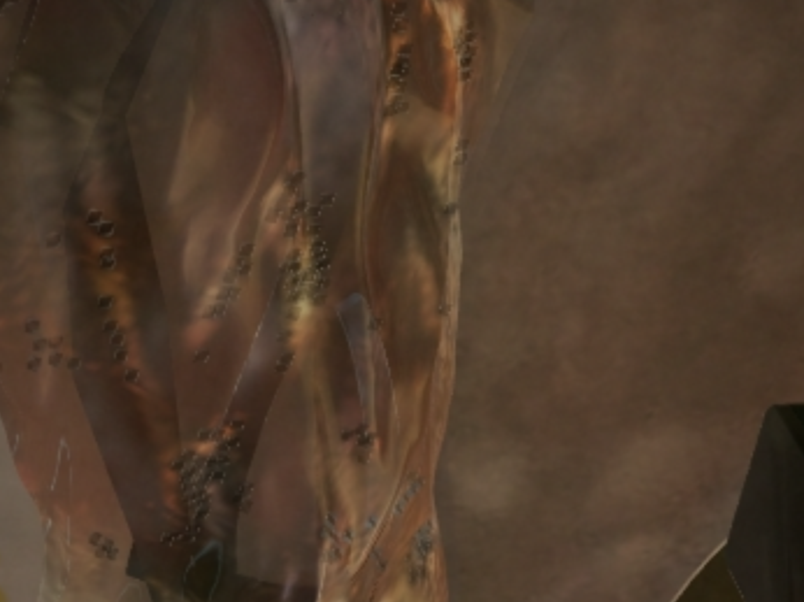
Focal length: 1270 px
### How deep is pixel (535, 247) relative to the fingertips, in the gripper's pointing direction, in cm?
About 5.1 centimetres

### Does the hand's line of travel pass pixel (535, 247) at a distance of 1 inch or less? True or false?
False

